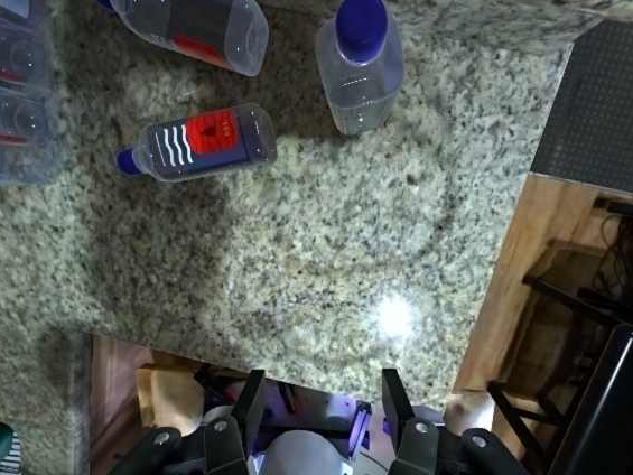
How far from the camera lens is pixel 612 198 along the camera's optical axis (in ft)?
3.435

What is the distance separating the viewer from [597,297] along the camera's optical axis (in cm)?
108.7

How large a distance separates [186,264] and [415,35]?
0.401 m

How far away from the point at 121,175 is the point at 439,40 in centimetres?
42.5

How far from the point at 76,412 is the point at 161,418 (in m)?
0.178

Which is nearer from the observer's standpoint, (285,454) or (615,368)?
(285,454)

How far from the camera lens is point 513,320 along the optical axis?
1.186m

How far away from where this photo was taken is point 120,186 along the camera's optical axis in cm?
39.3

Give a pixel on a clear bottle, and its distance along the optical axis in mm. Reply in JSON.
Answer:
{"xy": [375, 92], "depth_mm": 202}

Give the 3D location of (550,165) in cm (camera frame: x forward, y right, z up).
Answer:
(105.8, 92.2, 28.2)

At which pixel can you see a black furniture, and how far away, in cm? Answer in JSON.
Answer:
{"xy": [605, 419], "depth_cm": 75.3}

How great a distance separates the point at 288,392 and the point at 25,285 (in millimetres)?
446

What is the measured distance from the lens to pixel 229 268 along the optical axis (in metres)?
0.392

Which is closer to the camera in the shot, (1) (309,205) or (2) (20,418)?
(1) (309,205)

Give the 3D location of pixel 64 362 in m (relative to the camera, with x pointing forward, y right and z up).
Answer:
(0.461, -0.394, -0.197)

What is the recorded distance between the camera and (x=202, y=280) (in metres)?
0.401

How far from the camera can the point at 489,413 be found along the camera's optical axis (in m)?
0.506

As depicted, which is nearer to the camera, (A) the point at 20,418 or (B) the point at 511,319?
(A) the point at 20,418

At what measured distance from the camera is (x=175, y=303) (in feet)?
1.358
